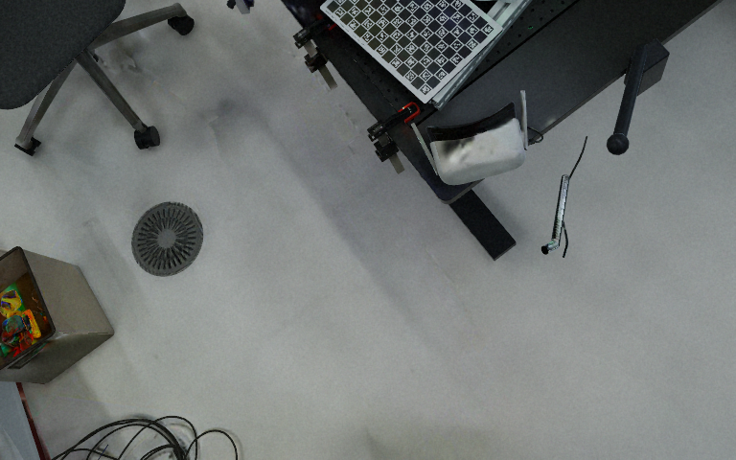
Depth estimate for the office chair near <74, 27>, please. Tell me briefly.
Approximately 2.10 m.
Estimate depth: the point at <176, 241>. Tell me briefly.
The camera is 2.35 m from the point at <176, 241>.
how about the vr headset near <505, 137>, is it farther than 3 m from the camera
no
